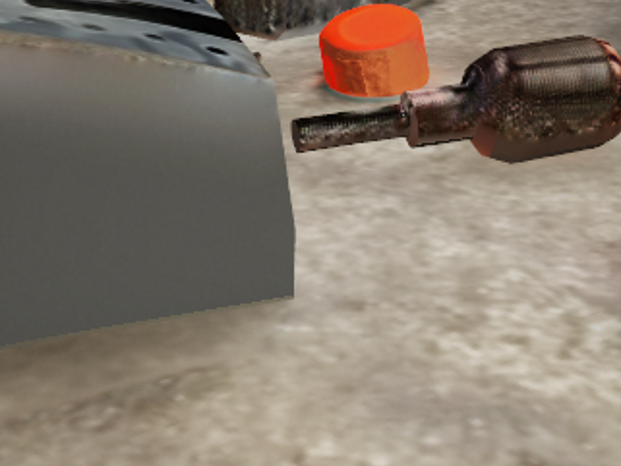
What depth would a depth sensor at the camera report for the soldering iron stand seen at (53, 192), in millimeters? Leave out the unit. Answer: 319
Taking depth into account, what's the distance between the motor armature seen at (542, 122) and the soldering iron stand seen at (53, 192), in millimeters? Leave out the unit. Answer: 159
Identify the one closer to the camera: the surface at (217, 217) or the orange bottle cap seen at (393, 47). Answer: surface at (217, 217)
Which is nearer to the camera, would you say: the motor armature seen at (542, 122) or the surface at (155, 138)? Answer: surface at (155, 138)
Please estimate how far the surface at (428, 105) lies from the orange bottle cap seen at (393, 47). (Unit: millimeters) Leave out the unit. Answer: 79
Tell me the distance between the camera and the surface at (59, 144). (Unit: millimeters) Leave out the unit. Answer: 314
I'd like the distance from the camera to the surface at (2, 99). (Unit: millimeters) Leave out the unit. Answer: 304
